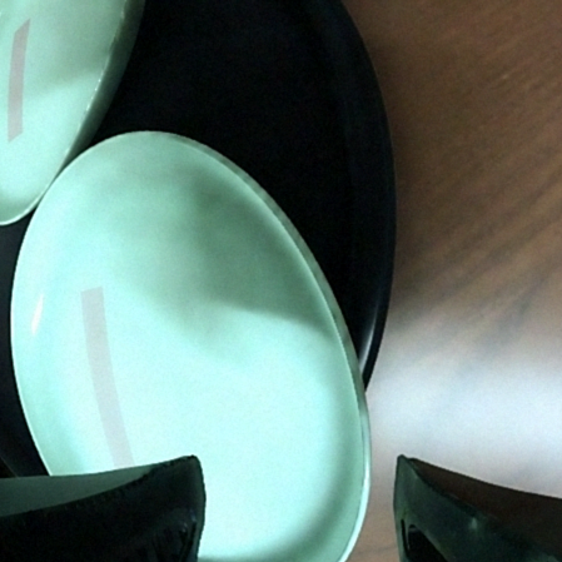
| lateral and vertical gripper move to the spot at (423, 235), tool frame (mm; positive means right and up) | [37, 57] |
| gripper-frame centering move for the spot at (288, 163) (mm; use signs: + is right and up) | [-6, 82] |
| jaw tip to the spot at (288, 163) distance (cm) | 9.6 |
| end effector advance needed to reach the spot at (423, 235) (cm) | 4.6 |
